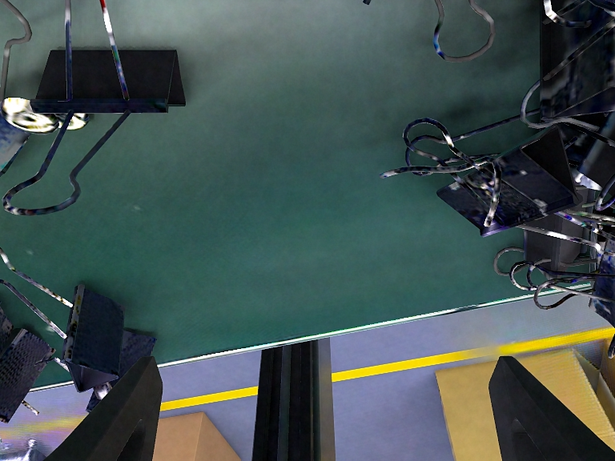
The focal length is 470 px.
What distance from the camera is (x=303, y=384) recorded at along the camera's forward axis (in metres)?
0.72

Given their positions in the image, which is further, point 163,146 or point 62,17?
point 163,146

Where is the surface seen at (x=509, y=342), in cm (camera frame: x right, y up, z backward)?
(62.8, -34.7, -147.3)

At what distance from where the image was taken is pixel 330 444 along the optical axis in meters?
0.72

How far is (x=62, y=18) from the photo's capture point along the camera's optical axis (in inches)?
7.43

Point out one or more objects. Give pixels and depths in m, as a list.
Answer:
- clip (531,172): 0.177 m

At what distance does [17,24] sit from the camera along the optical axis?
0.19m

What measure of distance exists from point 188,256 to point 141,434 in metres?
0.16

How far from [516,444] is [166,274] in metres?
0.21

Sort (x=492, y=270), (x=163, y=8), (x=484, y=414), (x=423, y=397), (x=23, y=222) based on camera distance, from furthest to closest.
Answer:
(x=423, y=397)
(x=484, y=414)
(x=492, y=270)
(x=23, y=222)
(x=163, y=8)

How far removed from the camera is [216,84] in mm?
206

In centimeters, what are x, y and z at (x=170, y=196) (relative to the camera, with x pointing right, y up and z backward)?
(-7.0, 1.7, -24.2)

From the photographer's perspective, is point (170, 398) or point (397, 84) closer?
point (397, 84)

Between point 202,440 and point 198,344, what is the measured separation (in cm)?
152.6

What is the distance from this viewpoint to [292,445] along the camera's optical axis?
66.6 cm

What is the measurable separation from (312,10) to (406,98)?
5.5 centimetres

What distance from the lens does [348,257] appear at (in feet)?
0.88

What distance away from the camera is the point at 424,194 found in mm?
242
